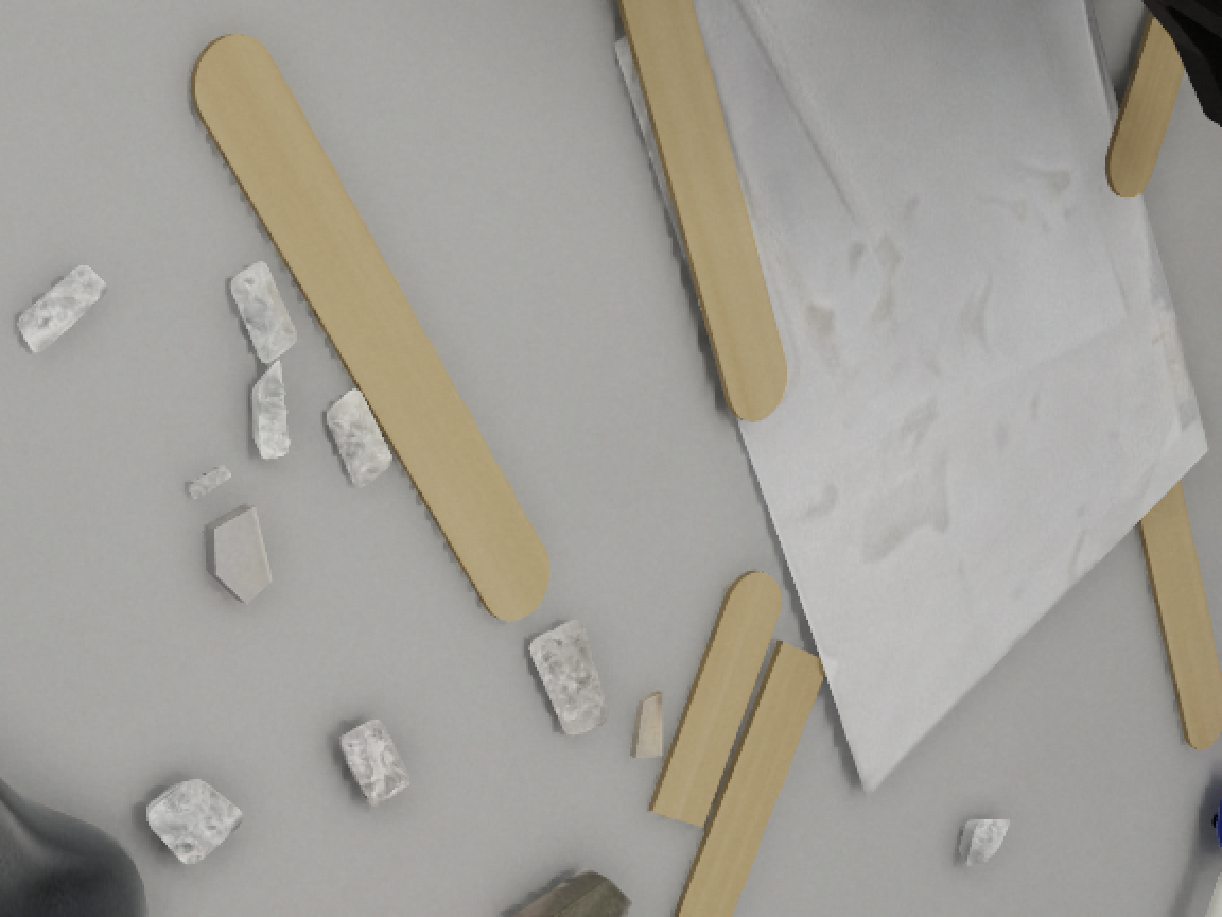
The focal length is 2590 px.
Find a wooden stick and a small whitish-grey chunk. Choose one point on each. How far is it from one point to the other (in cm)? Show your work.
Wooden stick: pixel (414, 429), depth ≈ 53.3 cm
Small whitish-grey chunk: pixel (196, 816), depth ≈ 51.1 cm
Offset across the image ≈ 8.8 cm
Depth offset = 53.3 − 51.1 = 2.2 cm
Distance = √(offset across the image² + depth offset²) = √(8.8² + 2.2²) = 9.1 cm
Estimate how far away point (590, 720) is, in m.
0.582
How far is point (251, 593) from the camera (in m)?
0.513
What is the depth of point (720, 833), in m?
0.620
